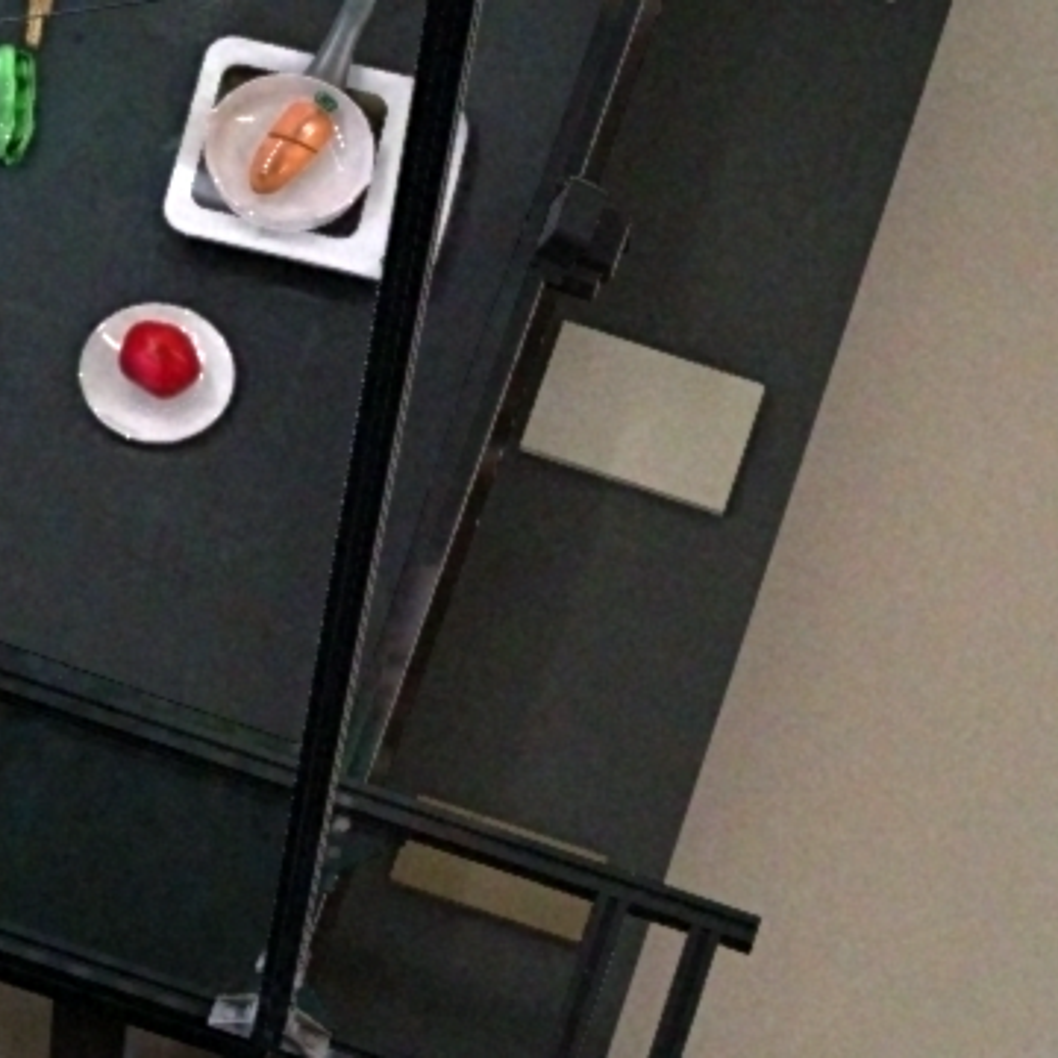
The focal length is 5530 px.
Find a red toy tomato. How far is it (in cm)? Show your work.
Position in the image: (154, 342)
Edges: (129, 329), (188, 387)
Size in pixels = sqrt((188 - 129)**2 + (387 - 329)**2) = 83 px
Actual size ~ 5.3 cm
Depth = focal length * actual size / size in pixels = 5530 * 5.3 / 83 = 353.1 cm
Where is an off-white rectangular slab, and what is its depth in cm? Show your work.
Position in the image: (692, 451)
Edges: (541, 384), (743, 450)
Size in pixels = sqrt((743 - 541)**2 + (450 - 384)**2) = 213 px
Actual size ~ 14.3 cm
Depth = focal length * actual size / size in pixels = 5530 * 14.3 / 213 = 371.3 cm
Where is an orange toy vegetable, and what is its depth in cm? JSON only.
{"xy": [304, 124], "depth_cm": 357.7}
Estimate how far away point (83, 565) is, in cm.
350.7
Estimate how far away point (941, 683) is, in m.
4.364
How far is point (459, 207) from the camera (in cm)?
364.2
